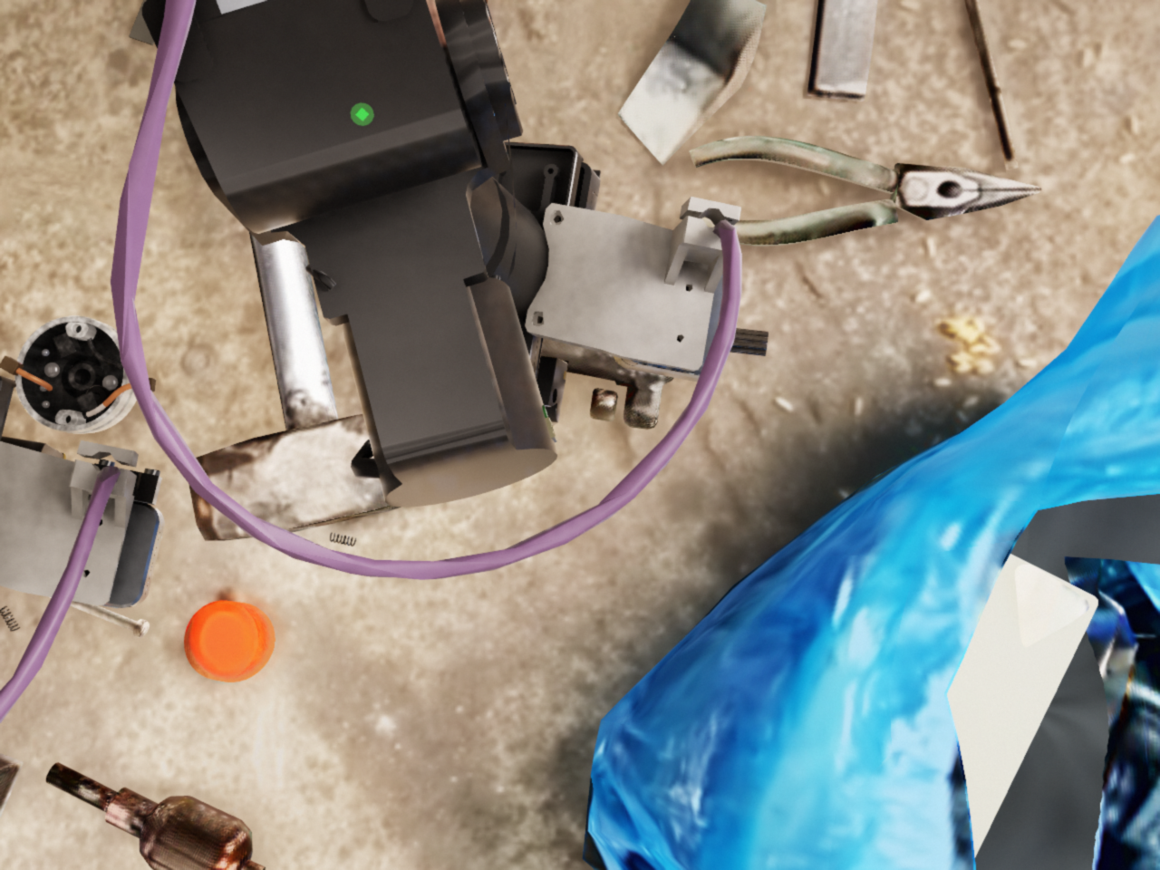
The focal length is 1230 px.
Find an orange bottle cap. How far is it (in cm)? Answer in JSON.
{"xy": [246, 628], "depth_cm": 56.8}
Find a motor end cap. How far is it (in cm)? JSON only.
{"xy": [78, 349], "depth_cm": 58.1}
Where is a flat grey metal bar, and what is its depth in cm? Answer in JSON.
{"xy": [845, 22], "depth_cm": 60.1}
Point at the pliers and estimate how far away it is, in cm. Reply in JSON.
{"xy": [913, 182], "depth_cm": 58.0}
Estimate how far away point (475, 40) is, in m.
0.324
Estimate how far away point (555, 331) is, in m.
0.471
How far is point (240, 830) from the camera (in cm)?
55.9
